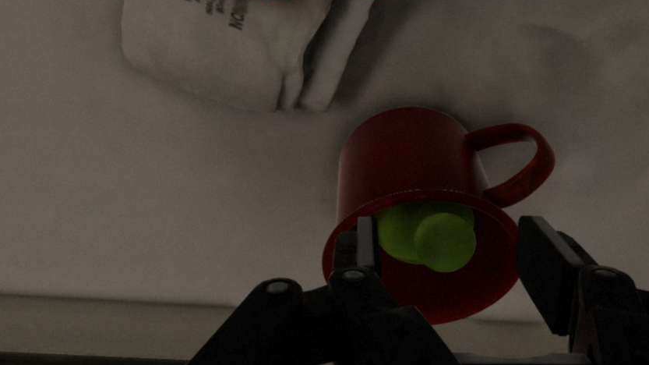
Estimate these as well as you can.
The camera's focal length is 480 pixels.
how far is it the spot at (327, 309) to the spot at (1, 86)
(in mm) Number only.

239

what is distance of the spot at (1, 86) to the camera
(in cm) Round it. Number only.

26

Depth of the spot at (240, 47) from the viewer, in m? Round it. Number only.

0.21

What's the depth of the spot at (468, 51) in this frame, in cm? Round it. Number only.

24

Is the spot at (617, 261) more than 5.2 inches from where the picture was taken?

Yes

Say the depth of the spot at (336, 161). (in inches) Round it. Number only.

11

